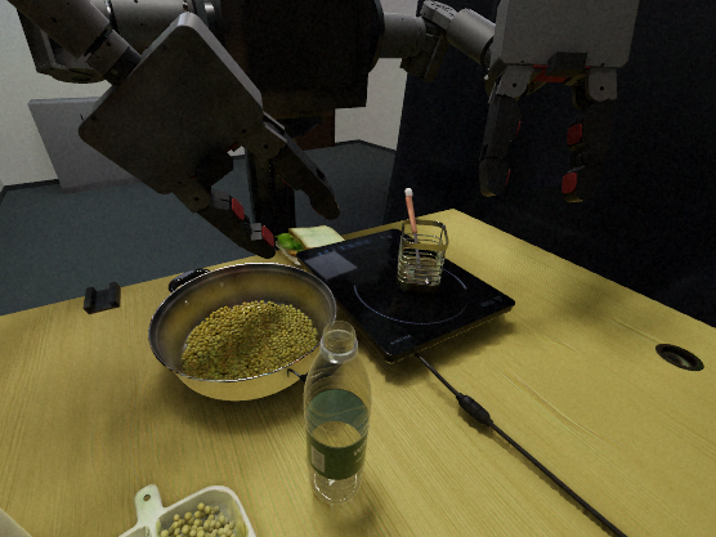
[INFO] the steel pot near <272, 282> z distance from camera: 0.644 meters.
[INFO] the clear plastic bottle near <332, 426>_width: 0.059 meters.
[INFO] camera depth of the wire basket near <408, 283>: 0.600 meters.
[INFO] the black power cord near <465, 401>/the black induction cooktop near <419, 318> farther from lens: The black induction cooktop.
